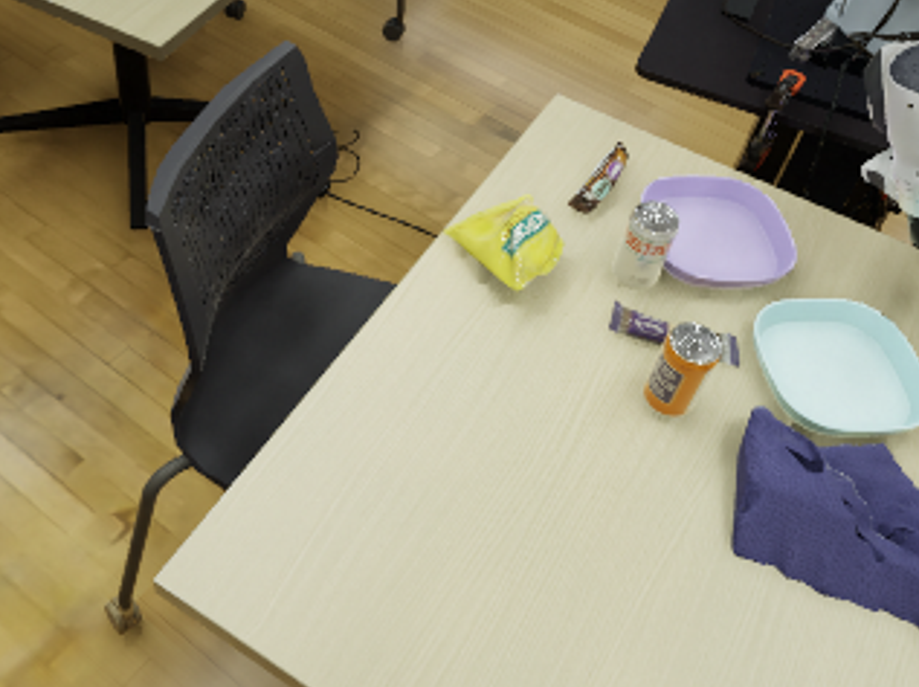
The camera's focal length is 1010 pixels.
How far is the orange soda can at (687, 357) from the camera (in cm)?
112.5
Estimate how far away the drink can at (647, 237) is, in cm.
123.4
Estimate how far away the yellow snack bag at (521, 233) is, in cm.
120.5
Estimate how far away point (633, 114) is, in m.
2.63
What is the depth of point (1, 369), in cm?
195.3
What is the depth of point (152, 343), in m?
2.02
